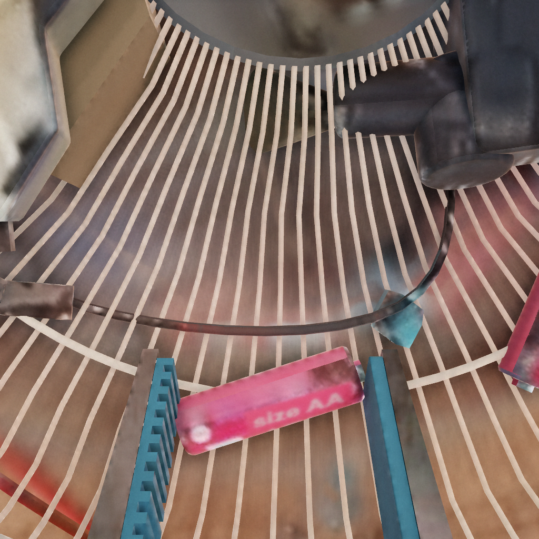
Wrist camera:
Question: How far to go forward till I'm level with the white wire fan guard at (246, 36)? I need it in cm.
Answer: About 4.9 centimeters along the axis.

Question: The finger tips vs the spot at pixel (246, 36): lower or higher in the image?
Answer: In the image, the finger tips appear lower than the spot at pixel (246, 36).

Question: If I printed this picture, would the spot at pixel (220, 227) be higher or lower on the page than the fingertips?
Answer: In the picture, the spot at pixel (220, 227) appears higher than the fingertips.

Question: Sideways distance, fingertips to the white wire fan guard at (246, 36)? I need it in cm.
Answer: It comes to 0.5 centimeters to the left.

